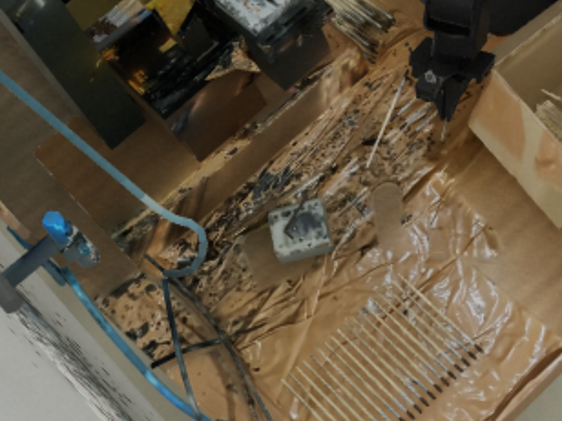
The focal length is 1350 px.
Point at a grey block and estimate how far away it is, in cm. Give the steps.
Position in the image: (305, 225)
Opposite edges: (271, 237), (328, 224)
Size in pixels = √((328 − 271)² + (237 − 224)²) = 58 px
Physical size ≈ 8.6 cm
Depth = focal length × physical size ÷ size in pixels = 1350 × 8.6 ÷ 58 = 200.2 cm
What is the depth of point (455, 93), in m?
1.778
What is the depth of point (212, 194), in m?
2.031
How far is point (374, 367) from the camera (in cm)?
186.4
